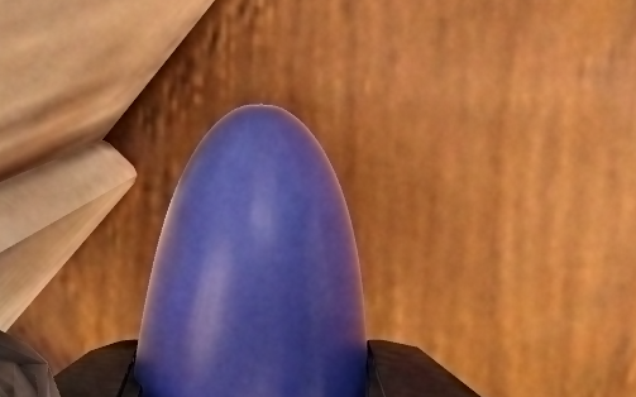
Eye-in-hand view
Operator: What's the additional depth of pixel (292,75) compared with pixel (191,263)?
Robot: 0.047 m.
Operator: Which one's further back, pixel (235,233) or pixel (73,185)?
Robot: Pixel (73,185).
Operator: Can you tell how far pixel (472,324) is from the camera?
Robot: 0.185 m.
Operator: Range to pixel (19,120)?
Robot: 0.137 m.
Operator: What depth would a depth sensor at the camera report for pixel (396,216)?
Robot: 0.183 m.
